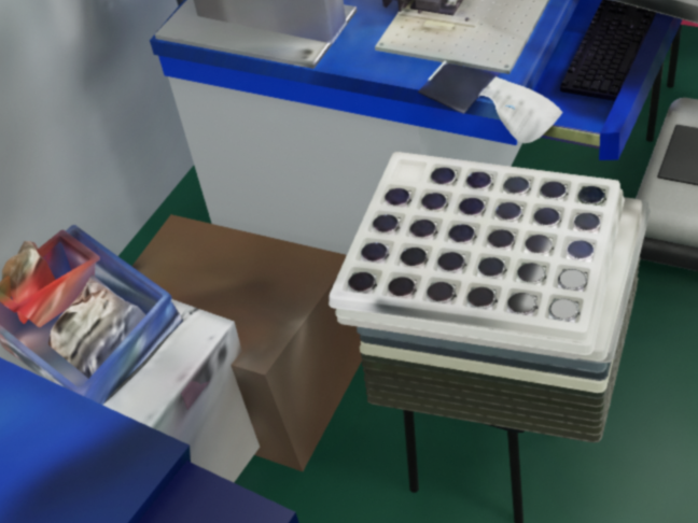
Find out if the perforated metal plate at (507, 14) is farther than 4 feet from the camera yes
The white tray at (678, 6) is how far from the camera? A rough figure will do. 8 feet
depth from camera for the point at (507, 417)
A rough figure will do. 7 feet
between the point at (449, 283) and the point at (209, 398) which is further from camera the point at (209, 398)
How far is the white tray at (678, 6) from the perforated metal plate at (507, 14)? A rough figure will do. 1 foot
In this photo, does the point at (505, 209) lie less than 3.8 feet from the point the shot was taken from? no
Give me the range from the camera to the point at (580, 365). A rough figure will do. 7 feet
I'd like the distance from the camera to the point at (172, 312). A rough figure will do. 8 feet
